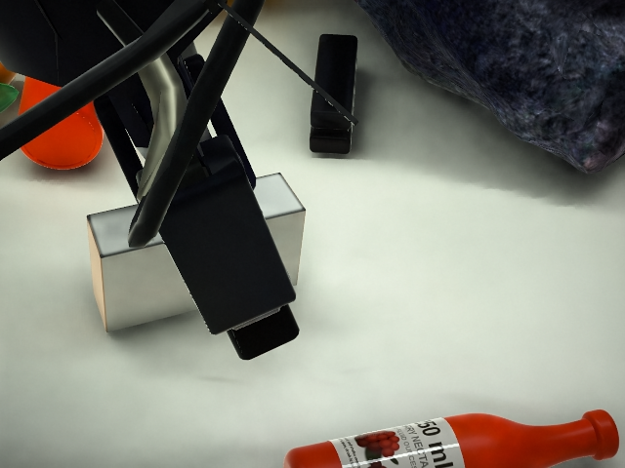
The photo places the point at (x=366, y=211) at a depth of 53.2 cm.
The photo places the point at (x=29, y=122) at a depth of 21.8 cm.
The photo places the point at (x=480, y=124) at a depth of 57.8 cm.
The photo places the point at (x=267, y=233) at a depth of 34.1 cm.
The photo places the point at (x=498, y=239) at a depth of 52.1 cm.
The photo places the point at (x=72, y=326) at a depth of 47.9 cm.
